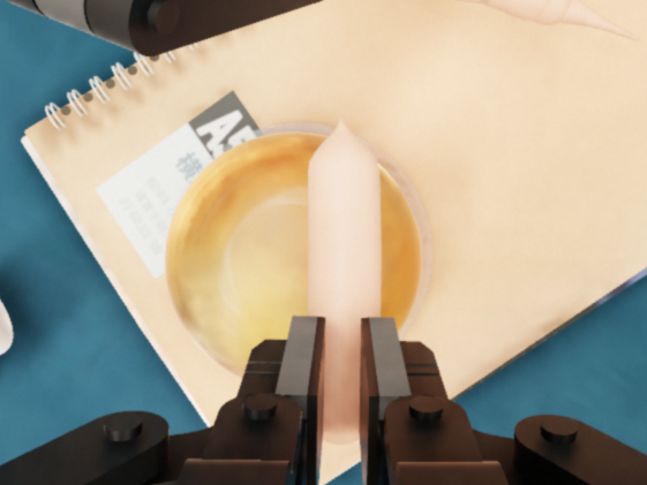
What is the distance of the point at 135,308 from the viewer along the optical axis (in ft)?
0.851

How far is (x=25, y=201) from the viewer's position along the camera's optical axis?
0.266 meters

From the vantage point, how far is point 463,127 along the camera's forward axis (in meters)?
0.253

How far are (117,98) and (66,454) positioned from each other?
0.173m

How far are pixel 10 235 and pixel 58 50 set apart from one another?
6.5 cm

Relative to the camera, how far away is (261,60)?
0.834 ft

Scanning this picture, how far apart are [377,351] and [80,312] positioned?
0.520 feet

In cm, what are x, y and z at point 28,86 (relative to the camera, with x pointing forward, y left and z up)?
(26.4, 9.9, 5.3)

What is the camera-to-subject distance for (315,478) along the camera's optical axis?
125 millimetres

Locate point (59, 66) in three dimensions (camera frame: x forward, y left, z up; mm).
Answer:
(264, 89, 60)

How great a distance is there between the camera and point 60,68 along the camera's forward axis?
26.4 cm

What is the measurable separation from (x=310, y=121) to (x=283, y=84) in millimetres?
15

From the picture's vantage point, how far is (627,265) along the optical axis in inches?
9.98

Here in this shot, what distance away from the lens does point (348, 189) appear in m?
0.152

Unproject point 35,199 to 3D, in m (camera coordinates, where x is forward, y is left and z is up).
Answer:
(0.266, 0.097, 0.015)

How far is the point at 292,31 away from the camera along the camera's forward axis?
25.3cm
